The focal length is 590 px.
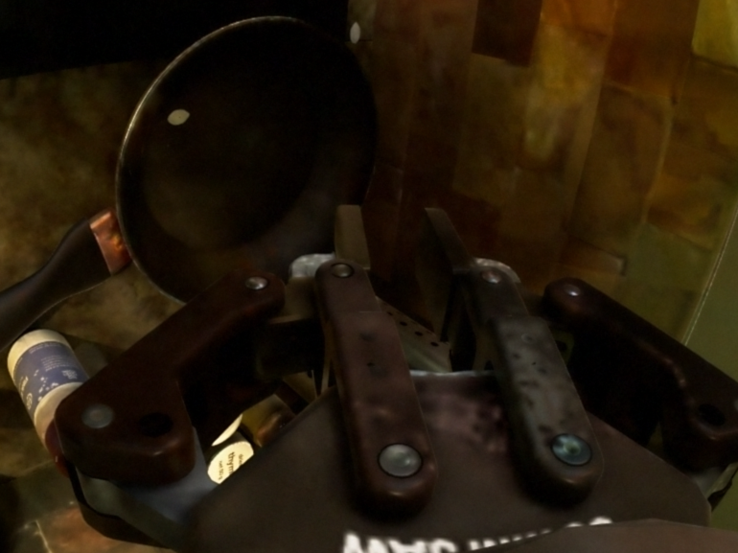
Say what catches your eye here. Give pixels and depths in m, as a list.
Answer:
- spice jar [46, 353]: 0.321 m
- black pan [269, 103]: 0.391 m

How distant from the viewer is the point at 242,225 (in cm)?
42.2

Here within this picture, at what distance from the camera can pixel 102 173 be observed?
1.088ft

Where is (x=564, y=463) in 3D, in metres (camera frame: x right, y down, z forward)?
(0.028, 0.026, 0.078)

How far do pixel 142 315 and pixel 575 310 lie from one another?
0.345 meters

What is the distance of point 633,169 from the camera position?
32.5 cm

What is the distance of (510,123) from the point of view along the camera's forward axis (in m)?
0.377

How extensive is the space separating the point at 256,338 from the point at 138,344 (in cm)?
2.8

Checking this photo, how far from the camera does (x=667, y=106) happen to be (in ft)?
0.977

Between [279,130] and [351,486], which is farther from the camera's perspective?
[279,130]

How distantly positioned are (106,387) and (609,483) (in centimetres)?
8.1

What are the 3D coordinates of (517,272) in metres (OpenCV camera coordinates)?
(0.105, -0.003, 0.411)

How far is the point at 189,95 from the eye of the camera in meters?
0.345

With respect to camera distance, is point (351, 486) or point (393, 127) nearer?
point (351, 486)

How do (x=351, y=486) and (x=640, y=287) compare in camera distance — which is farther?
(x=640, y=287)

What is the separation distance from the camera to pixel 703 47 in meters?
0.272

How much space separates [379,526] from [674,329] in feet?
1.049

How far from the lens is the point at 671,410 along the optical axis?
0.102 metres
